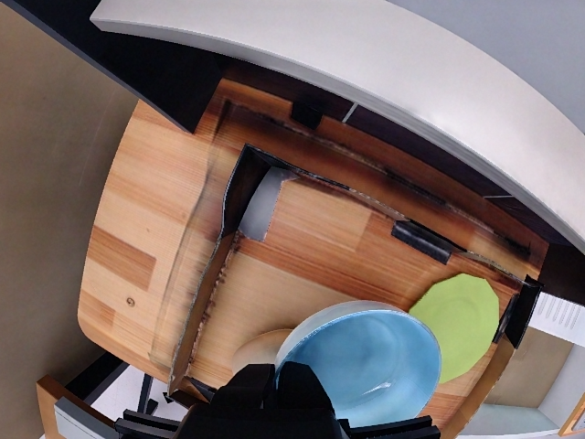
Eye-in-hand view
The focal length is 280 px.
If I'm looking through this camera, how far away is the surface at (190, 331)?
Roughly 17.4 centimetres.
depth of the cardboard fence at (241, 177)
Roughly 16.6 centimetres.
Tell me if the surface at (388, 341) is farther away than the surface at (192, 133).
No.
